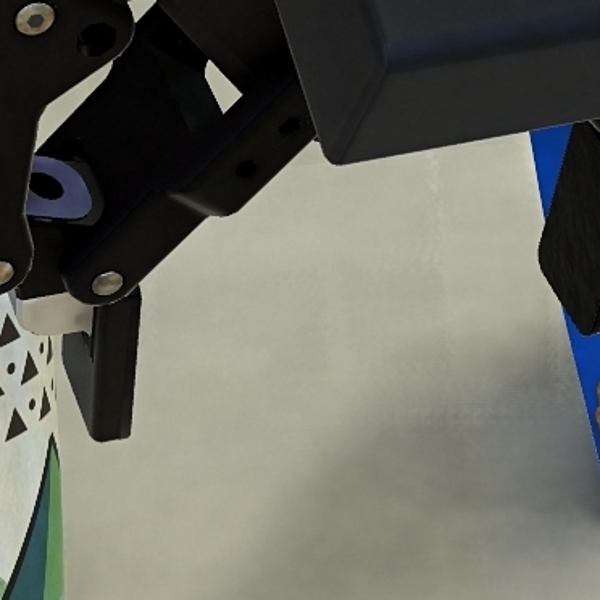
Where along the depth axis is point (531, 83), counting from the camera?
Options: 9.4 cm | 39.2 cm | 19.2 cm | 80.0 cm
19.2 cm
distance from camera to point (541, 186)?
Options: 52.3 cm | 24.8 cm
52.3 cm
What's the distance between point (504, 155) and point (292, 357)?
Options: 19.6 cm | 27.5 cm
27.5 cm
For this image, is the camera closer to point (292, 357) or not, when compared with point (234, 599)?
Options: No | Yes
No
Along the camera's viewing axis, how much farther is point (504, 155) than point (360, 341)?
Options: 16.0 cm | 23.7 cm
23.7 cm
At what distance from the camera does point (279, 384) appear?
Options: 68.5 cm | 168.7 cm | 107.5 cm
68.5 cm
how far is point (279, 384) from point (360, 341) in real life
Options: 9.9 cm | 4.5 cm | 6.7 cm
4.5 cm
Checking: how far is point (541, 186) from point (234, 599)?
Options: 12.7 cm | 7.6 cm
12.7 cm
